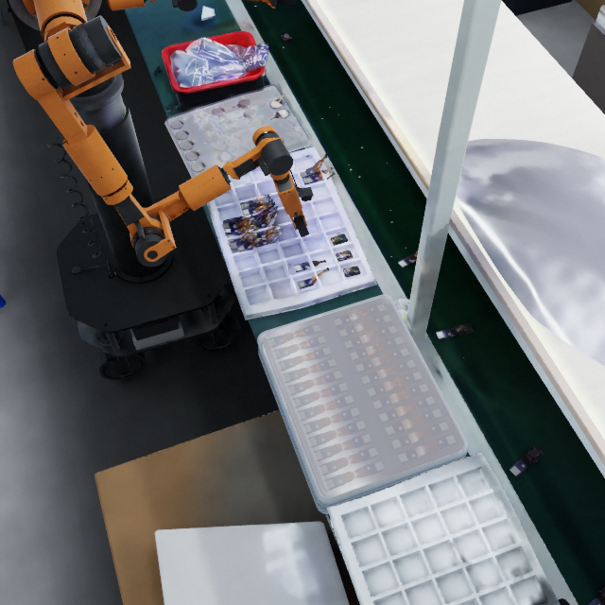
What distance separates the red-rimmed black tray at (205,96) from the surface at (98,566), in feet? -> approx 4.6 ft
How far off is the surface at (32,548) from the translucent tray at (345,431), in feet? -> Somewhere around 4.0 ft.
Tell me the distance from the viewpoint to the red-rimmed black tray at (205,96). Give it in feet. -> Maybe 6.9 ft.
